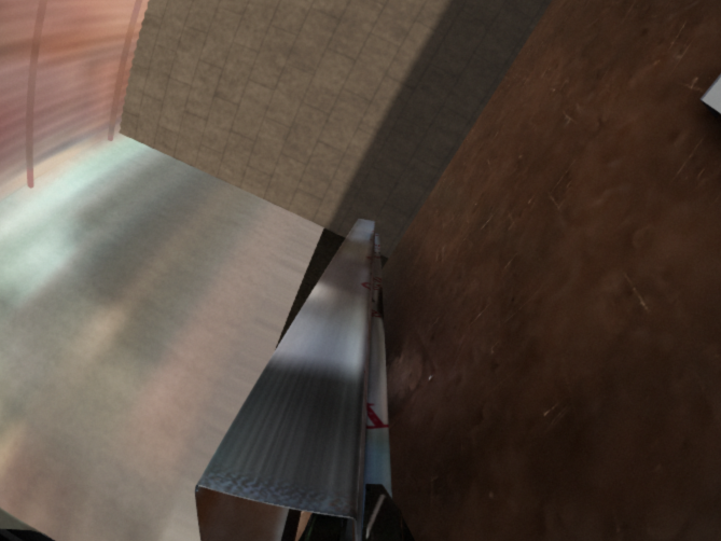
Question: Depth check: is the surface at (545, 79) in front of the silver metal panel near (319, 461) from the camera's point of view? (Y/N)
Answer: N.

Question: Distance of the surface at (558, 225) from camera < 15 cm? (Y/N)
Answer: N.

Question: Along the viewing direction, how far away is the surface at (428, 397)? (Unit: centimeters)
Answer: Approximately 38 cm.

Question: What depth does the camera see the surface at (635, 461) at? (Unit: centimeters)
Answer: Approximately 13 cm.

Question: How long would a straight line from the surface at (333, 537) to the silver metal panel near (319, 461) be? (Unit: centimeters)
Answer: Approximately 3 cm.

